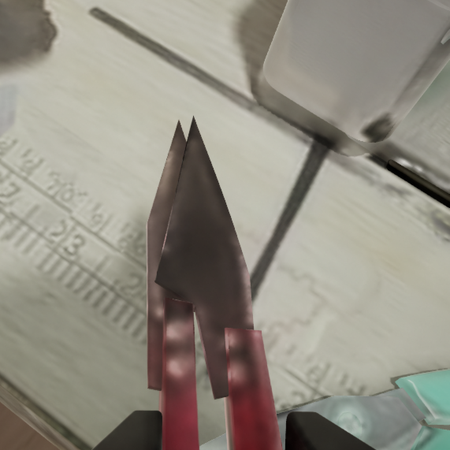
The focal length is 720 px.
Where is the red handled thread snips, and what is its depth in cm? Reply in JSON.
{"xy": [204, 284], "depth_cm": 11.4}
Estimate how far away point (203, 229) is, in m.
0.12
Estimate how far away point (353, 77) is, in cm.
18.8
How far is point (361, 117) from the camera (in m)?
0.20
